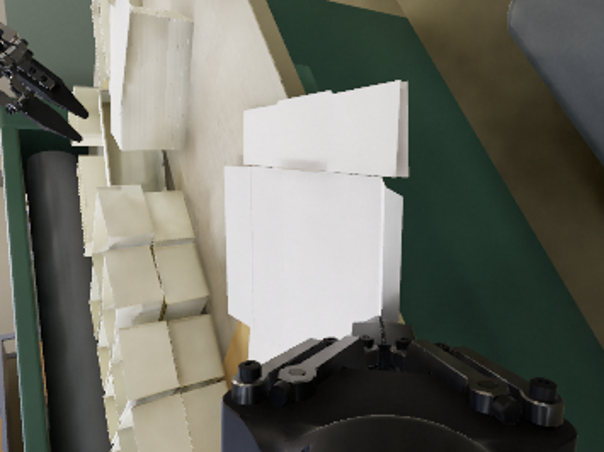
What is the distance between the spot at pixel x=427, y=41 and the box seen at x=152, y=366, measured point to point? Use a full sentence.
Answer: From the spot at pixel x=427, y=41 to the box seen at x=152, y=366 it is 120.3 cm.
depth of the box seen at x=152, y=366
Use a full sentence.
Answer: The camera's distance to the box seen at x=152, y=366 comes out to 49.9 cm.
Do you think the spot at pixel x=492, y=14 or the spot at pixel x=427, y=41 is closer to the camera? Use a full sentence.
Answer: Between the spot at pixel x=492, y=14 and the spot at pixel x=427, y=41, the lens is nearest to the spot at pixel x=492, y=14.
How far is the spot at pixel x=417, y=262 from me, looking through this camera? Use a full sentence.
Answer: The camera's distance to the spot at pixel x=417, y=262 comes out to 86.4 cm.
